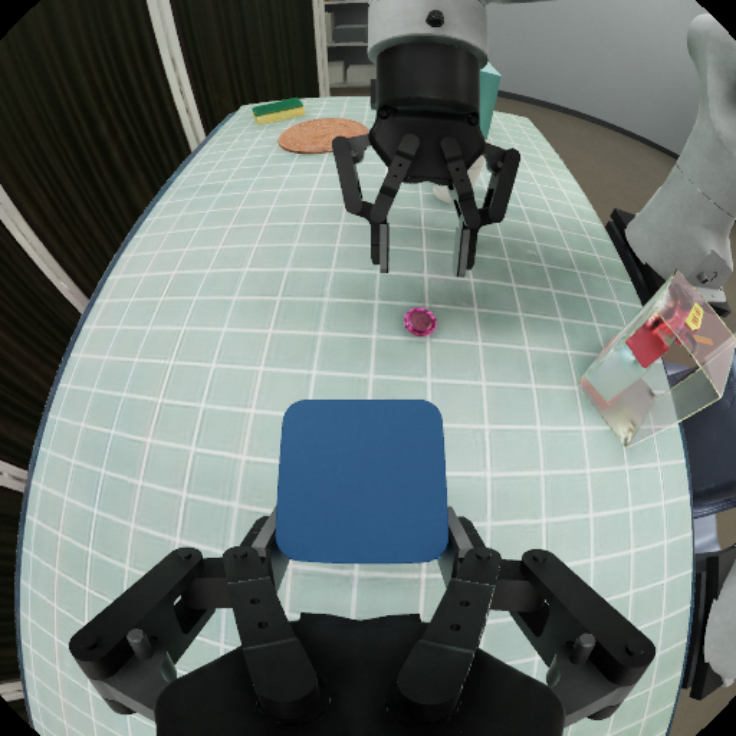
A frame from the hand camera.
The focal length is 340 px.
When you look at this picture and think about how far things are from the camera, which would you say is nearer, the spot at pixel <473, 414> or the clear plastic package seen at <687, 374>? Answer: the clear plastic package seen at <687, 374>
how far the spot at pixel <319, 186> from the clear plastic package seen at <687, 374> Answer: 45.8 centimetres
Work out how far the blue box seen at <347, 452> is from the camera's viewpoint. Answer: 12.1 centimetres
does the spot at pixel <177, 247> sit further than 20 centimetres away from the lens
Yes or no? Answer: yes
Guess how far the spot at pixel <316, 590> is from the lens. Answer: 20.4 centimetres
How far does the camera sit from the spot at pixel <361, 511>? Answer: 11.2 centimetres
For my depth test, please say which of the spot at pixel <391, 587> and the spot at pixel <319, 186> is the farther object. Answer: the spot at pixel <319, 186>
